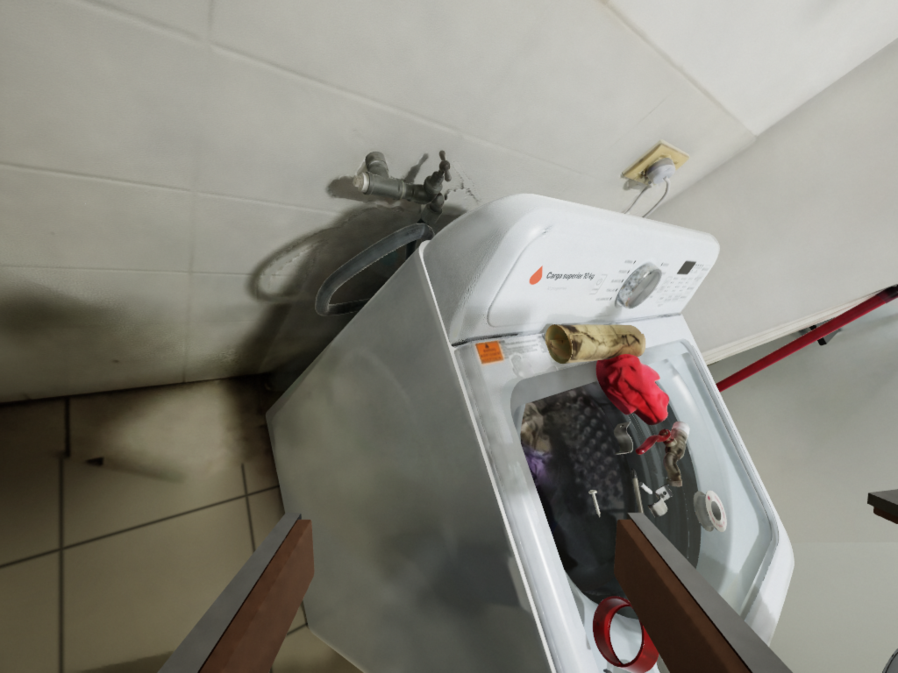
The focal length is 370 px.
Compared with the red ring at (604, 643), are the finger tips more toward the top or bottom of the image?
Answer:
top
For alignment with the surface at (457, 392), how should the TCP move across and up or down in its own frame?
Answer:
5 mm to the right, 53 mm down
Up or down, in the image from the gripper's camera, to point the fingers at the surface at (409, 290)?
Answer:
up
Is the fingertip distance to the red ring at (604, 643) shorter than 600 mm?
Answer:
yes
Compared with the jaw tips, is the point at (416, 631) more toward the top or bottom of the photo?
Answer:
bottom
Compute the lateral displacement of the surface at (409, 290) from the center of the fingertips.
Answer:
52 mm to the left
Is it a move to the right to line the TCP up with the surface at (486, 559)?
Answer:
yes
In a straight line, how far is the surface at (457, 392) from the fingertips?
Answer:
about 320 mm
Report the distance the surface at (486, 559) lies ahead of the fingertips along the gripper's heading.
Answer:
about 280 mm
